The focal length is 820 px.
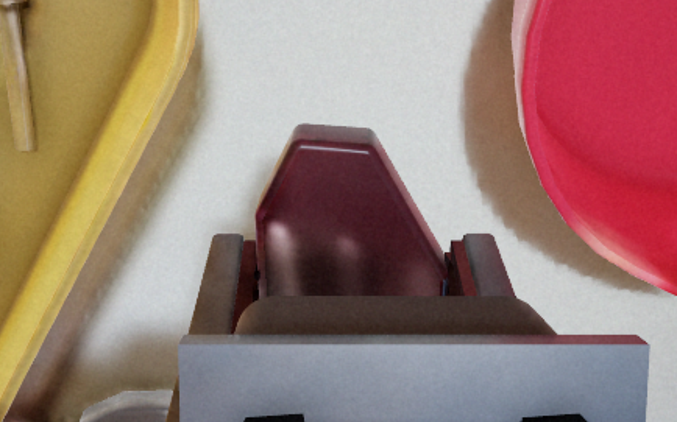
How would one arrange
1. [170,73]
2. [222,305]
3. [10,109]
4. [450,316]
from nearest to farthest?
[450,316], [222,305], [170,73], [10,109]

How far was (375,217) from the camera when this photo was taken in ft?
0.437

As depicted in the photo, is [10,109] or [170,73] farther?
[10,109]

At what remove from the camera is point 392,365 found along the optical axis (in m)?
0.047

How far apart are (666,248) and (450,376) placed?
206 millimetres

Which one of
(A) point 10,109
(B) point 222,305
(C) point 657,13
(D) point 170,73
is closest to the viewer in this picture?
(B) point 222,305

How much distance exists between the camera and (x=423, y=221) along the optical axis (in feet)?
0.463

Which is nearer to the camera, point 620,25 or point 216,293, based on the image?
point 216,293

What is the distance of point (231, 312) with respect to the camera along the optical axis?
0.124 m

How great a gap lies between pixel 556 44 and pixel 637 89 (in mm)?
31

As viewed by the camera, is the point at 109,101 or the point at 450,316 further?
the point at 109,101

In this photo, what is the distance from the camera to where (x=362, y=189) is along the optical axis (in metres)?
0.131

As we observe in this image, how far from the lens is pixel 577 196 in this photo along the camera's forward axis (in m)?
0.226

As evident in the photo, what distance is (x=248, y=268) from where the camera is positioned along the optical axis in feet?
0.438

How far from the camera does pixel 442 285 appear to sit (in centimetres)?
13.9

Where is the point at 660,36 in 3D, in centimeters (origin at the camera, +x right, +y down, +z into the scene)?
(9.9, -5.4, 25.3)

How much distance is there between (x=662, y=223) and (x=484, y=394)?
21.9 centimetres

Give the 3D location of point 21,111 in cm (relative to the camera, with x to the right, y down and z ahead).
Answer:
(-8.4, -2.6, 21.5)

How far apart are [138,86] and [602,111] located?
149 millimetres

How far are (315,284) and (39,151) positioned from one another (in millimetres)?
122

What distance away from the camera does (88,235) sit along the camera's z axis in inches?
6.56

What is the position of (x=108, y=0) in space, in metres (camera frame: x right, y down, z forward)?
(-0.061, -0.056, 0.215)
